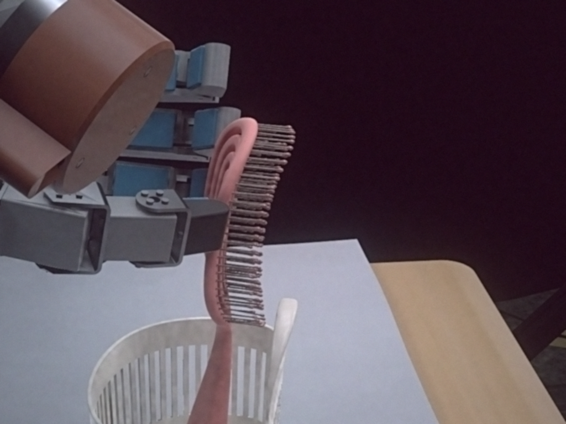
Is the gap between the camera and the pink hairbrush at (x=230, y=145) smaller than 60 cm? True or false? False.
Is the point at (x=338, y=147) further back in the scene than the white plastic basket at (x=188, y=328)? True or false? True.
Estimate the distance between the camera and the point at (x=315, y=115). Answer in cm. Depth: 220 cm.
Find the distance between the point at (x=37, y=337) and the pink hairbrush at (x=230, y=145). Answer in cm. Around 37 cm, point to point.
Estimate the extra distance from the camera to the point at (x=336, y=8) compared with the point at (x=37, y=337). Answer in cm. 105 cm farther.
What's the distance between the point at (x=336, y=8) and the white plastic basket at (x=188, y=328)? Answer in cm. I'd say 129 cm.
